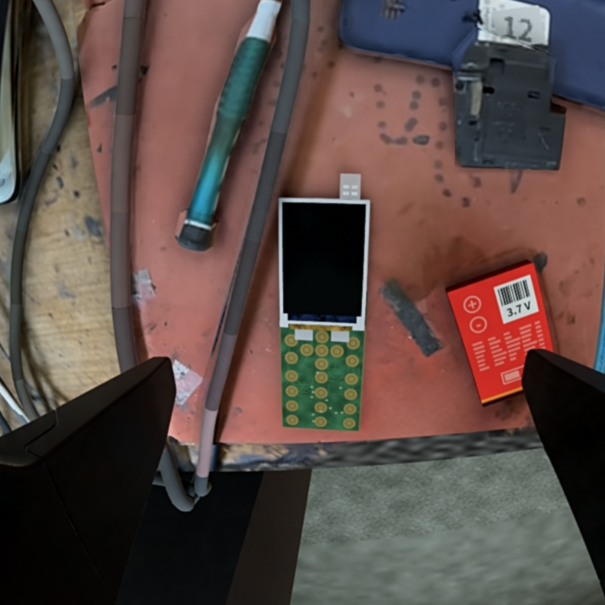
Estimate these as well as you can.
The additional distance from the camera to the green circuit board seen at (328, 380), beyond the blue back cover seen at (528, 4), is 6 centimeters.
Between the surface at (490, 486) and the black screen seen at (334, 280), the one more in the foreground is the black screen seen at (334, 280).
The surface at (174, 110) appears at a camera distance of 16 centimeters.
